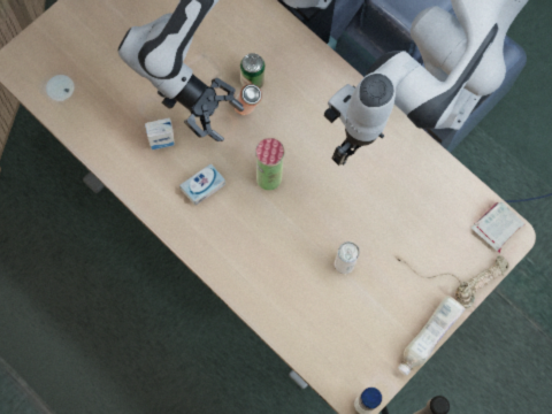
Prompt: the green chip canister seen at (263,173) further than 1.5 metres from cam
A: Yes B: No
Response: A

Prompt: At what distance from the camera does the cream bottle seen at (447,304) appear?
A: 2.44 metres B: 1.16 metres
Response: A

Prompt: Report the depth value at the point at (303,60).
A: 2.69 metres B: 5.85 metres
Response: A

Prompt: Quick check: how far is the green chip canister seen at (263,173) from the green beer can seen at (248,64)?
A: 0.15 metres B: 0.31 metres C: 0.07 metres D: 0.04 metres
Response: B

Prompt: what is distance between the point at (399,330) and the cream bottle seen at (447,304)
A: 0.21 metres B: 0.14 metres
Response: B

